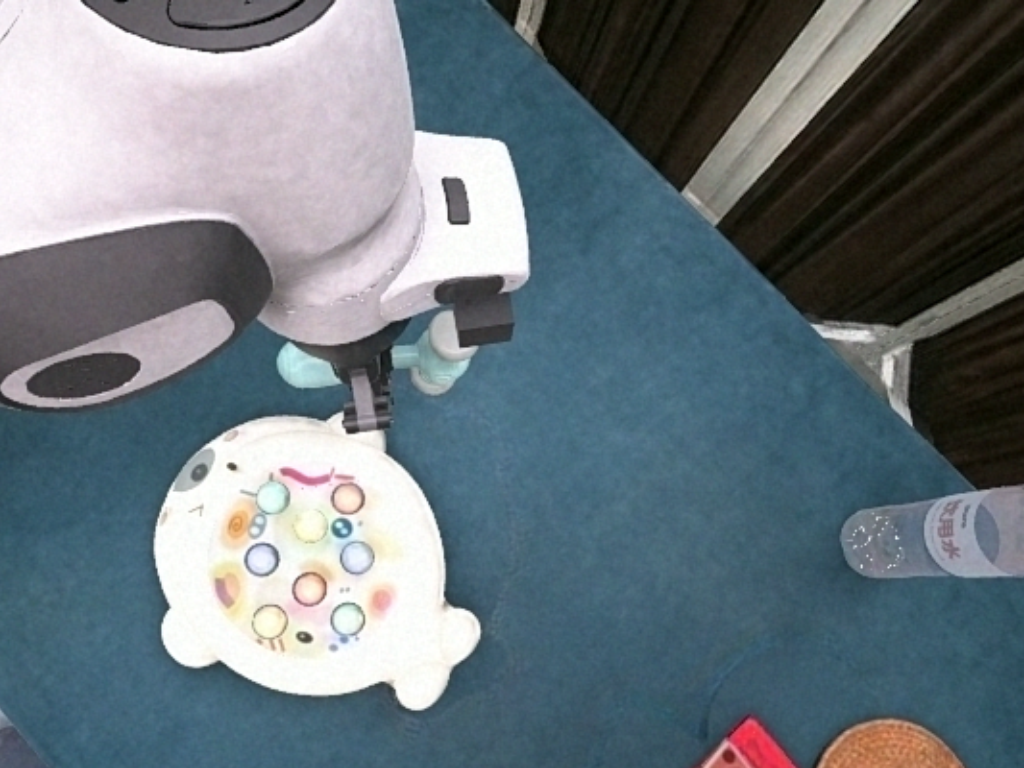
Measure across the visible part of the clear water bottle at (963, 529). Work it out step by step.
Real size ≈ 6.0 cm
Edge pixels: (962, 493), (965, 577)
Size in the image = √((965 − 962)² + (577 − 493)²) = 84 px
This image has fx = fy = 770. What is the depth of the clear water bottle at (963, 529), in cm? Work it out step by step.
Depth = focal length × real size ÷ size in the image = 770 × 6.0 ÷ 84 = 55.0 cm
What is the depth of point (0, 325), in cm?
20.1
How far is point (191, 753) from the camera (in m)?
0.57
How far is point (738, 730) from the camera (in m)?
0.62
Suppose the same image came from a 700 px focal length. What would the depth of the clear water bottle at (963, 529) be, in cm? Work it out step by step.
Depth = focal length × real size ÷ size in the image = 700 × 6.0 ÷ 84 = 50.0 cm
